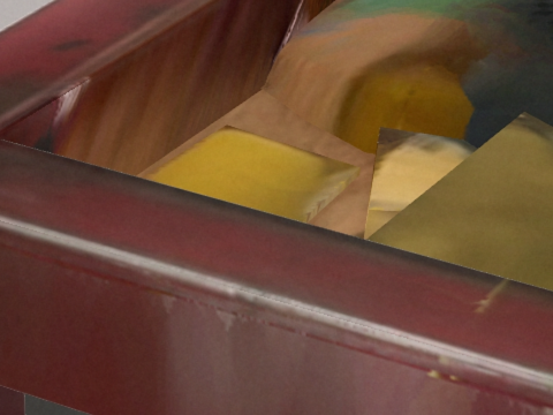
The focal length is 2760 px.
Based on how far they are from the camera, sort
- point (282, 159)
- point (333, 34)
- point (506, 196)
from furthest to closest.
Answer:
1. point (333, 34)
2. point (282, 159)
3. point (506, 196)

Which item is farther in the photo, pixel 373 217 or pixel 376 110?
pixel 376 110

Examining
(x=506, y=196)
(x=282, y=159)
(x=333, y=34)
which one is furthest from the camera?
(x=333, y=34)

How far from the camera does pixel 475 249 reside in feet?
2.008

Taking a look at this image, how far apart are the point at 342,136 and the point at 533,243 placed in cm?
9.4

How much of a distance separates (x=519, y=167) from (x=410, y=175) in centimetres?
2.7

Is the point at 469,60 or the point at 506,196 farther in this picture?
the point at 469,60

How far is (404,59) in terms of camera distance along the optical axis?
0.701 metres

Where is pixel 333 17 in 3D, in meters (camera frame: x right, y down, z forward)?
(0.015, -0.051, 0.736)

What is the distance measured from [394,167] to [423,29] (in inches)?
2.46

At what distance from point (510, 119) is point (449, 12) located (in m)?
0.046

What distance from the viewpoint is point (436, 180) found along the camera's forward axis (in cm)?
65.5

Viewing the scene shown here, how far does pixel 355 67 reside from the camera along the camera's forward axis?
0.703 m

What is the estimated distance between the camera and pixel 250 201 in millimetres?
655

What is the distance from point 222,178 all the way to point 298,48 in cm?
6.9

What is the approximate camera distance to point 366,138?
688 millimetres

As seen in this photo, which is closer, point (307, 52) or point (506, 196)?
point (506, 196)

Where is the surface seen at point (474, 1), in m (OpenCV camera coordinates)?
(0.052, -0.054, 0.720)

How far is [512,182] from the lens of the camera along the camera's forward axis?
640 mm

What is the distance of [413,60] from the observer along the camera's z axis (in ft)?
2.297

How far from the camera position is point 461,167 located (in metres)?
0.646

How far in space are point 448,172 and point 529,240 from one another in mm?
49

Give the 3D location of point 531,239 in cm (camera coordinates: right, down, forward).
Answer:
(5.7, 0.7, 61.6)
